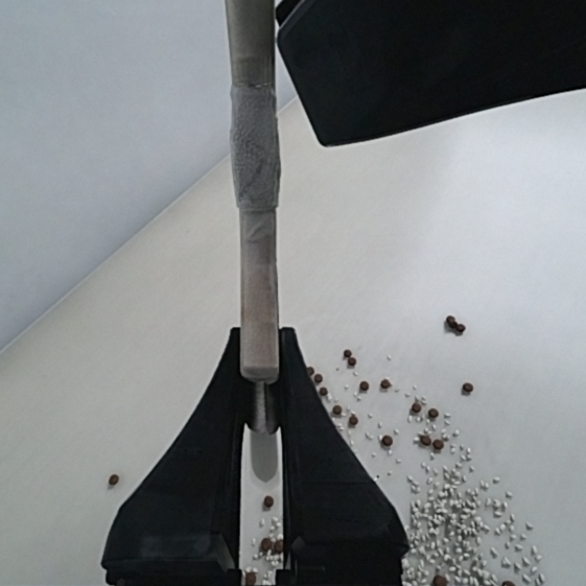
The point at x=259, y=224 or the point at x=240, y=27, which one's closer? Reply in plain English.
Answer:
Closer: the point at x=240, y=27
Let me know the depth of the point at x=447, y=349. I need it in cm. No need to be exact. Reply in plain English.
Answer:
Approximately 30 centimeters.
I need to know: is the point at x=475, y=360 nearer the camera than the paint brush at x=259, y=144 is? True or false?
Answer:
False.
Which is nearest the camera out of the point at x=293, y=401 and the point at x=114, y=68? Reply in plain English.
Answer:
Going with the point at x=293, y=401.
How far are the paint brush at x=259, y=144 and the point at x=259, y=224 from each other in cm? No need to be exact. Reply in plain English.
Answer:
Approximately 2 centimeters.
